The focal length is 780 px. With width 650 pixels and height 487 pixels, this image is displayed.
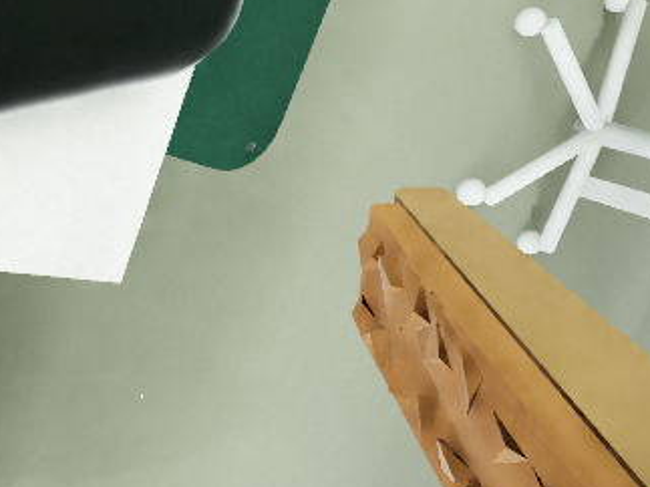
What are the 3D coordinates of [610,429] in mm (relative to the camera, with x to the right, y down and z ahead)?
(12, 9, 43)

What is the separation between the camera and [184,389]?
4.319ft

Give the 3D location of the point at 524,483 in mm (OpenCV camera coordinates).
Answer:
(9, 12, 46)

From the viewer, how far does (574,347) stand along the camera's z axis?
0.049 meters

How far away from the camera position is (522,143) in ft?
6.171

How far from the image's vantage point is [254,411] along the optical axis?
149.5cm

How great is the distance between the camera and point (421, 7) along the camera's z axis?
141.9 centimetres

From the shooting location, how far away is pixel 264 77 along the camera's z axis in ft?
2.690

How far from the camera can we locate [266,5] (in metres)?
0.783

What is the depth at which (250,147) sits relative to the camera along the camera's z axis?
0.845 m

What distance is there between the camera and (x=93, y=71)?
0.261ft
